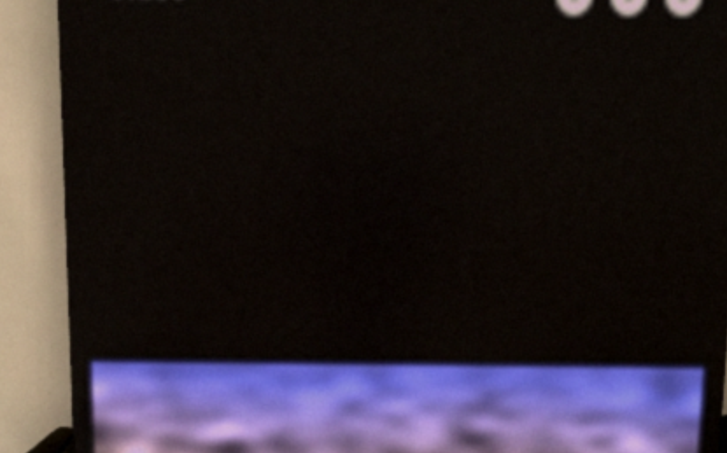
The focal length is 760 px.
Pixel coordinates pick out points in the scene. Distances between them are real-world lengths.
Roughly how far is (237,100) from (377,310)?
0.095ft

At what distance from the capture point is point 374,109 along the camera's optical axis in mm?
88

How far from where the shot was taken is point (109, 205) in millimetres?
87

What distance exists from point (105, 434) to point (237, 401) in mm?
16

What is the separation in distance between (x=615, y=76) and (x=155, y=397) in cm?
6.5

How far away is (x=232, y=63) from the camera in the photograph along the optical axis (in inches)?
3.41

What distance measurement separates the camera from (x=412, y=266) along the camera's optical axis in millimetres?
89

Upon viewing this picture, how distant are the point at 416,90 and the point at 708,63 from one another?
0.107 feet

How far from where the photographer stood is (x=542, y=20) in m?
0.088

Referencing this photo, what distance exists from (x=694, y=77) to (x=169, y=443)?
0.074 metres

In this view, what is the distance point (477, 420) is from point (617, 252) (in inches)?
1.00

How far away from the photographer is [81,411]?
8.9 cm

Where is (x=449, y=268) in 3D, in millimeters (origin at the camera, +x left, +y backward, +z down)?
(-10, -89, 5)

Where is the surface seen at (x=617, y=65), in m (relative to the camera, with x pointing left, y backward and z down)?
(-0.028, -0.088, -0.018)

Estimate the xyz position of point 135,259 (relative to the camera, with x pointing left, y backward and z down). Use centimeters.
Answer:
(2.7, -8.8, 0.4)

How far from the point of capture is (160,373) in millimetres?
89

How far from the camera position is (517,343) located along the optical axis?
9.0cm

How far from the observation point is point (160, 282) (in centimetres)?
8.8
